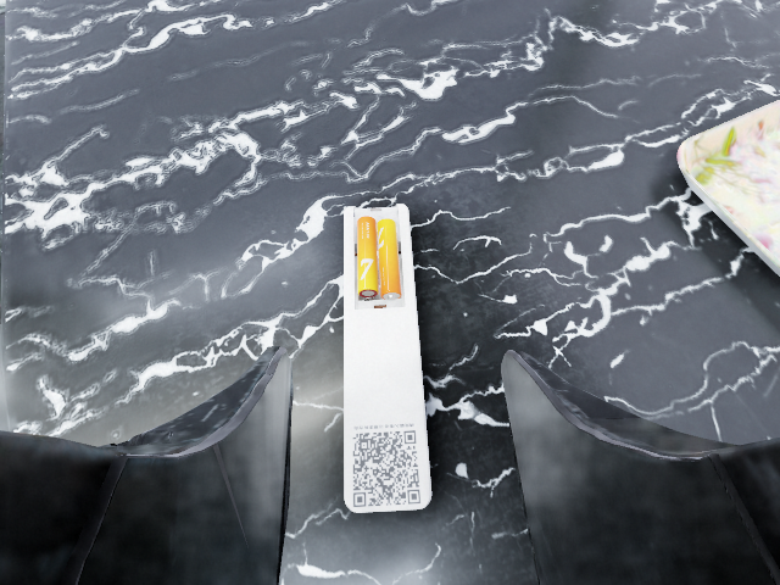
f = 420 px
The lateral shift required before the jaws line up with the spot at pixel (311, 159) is 56 millimetres to the left.
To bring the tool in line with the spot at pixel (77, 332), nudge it left.
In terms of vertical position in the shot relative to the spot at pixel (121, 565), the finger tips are further up.
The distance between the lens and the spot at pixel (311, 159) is 275 millimetres.
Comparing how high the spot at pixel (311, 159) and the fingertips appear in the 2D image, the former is higher.
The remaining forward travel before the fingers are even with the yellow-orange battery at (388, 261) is 69 millimetres.
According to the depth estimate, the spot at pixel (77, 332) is 224 millimetres from the camera.
